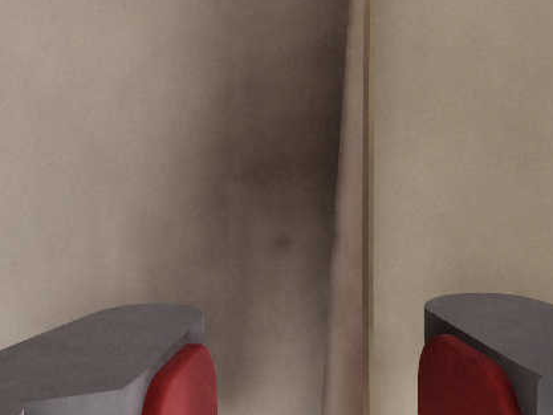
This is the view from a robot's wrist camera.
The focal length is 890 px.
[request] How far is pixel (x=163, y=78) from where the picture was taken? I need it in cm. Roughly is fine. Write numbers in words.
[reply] seventeen centimetres
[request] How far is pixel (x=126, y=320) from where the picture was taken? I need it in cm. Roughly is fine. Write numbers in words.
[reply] fourteen centimetres
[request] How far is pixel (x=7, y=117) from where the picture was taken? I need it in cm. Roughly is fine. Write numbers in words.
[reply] seventeen centimetres
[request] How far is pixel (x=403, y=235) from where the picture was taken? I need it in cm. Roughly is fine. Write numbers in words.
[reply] nineteen centimetres
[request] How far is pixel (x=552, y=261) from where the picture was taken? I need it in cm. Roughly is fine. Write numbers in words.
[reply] nineteen centimetres
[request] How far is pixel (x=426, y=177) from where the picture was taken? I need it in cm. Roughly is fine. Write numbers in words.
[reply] nineteen centimetres
